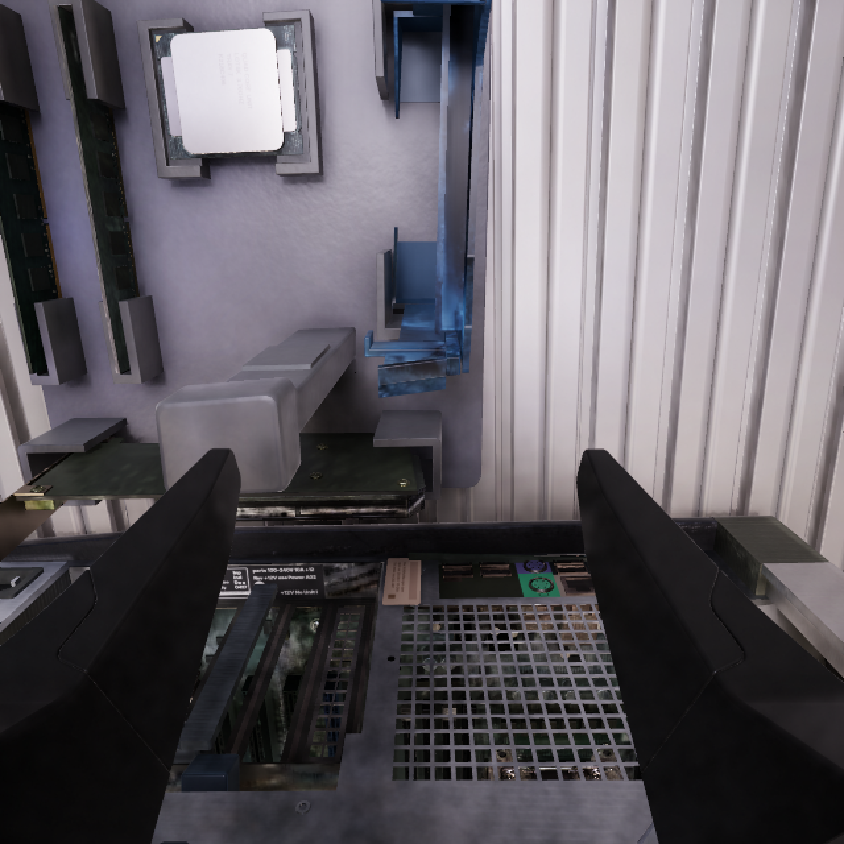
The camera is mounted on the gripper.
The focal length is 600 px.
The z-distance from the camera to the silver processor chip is 234 mm.
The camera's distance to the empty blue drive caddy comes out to 145 mm.
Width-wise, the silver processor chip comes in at 54 mm.
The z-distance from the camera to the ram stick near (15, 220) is 243 mm.
